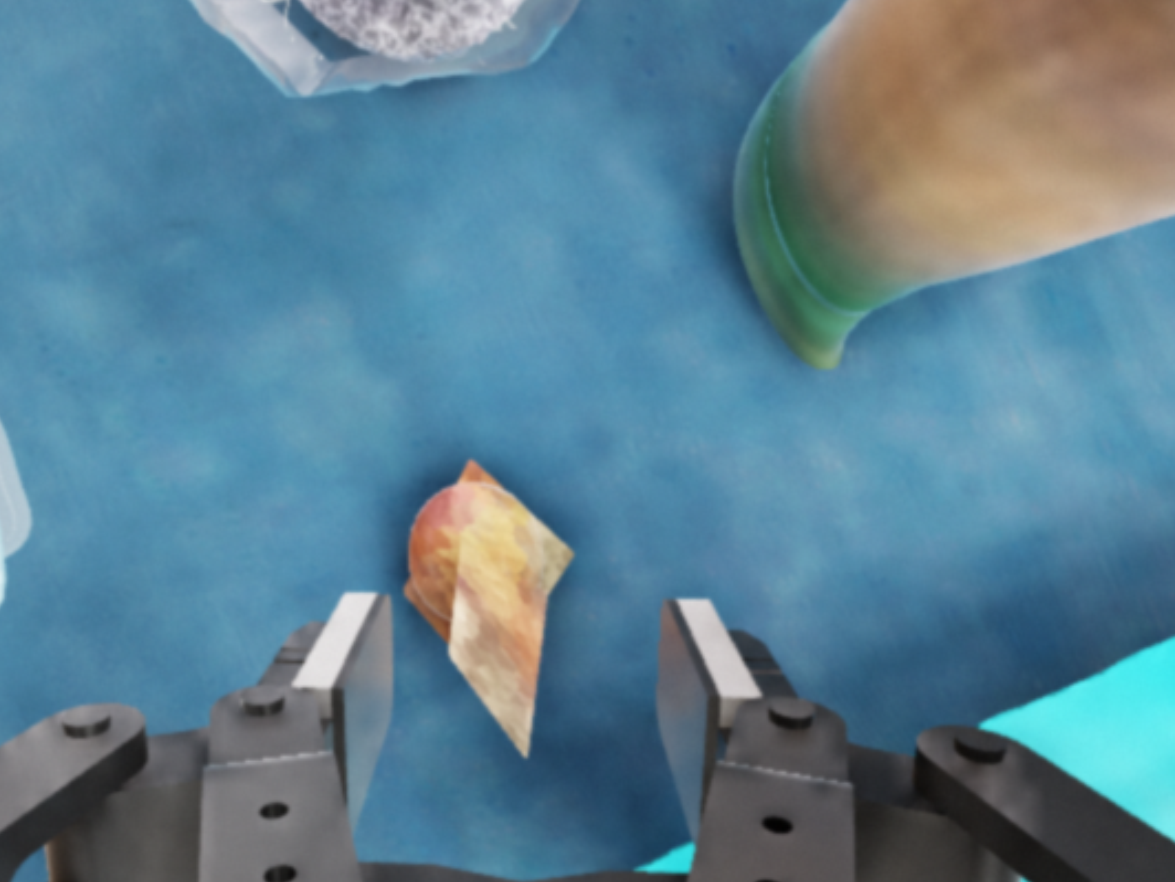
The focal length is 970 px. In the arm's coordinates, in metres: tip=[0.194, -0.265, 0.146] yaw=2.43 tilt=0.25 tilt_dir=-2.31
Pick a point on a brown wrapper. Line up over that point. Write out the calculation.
Brown wrapper: at (458, 567)
Spot straight below the gripper: (523, 623)
Gap right in the image ≈ -0.013 m
Gap up in the image ≈ 0.012 m
Image right, in the arm's axes = (cos(yaw), sin(yaw)) = (cos(2.43), sin(2.43)) = (-0.757, 0.653)
Image up, in the arm's axes = (-sin(yaw), cos(yaw)) = (-0.653, -0.757)
Move = gap right × image right + gap up × image up = -0.013 × (-0.757, 0.653) + 0.012 × (-0.653, -0.757) = (0.002, -0.018) m
Goal = tip + move = (0.194, -0.265) + (0.002, -0.018) = (0.196, -0.283) m
Distance to move = √(0.002² + (-0.018)²) = 0.018 m
Lined up already (within 0.02 m)? 0.018 < 0.02, so yes
